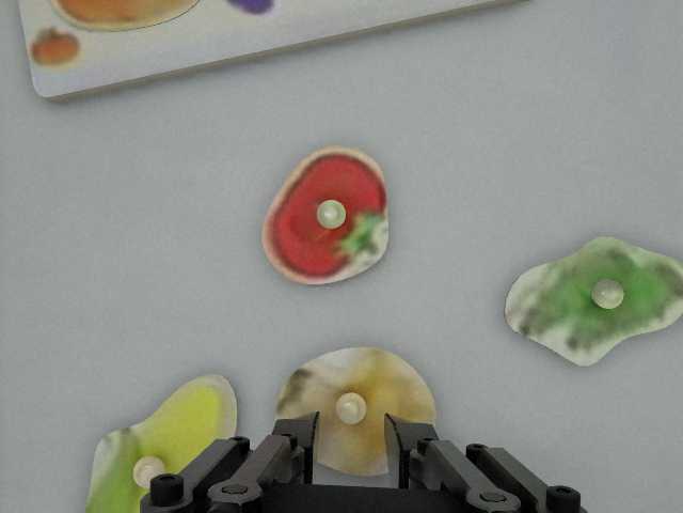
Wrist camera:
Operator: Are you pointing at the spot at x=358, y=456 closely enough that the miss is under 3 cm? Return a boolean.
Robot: True
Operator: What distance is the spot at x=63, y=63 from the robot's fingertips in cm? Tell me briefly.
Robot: About 19.0 cm from the spot at x=63, y=63.
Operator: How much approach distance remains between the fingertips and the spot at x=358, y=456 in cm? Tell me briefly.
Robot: That'd be 0.7 cm.
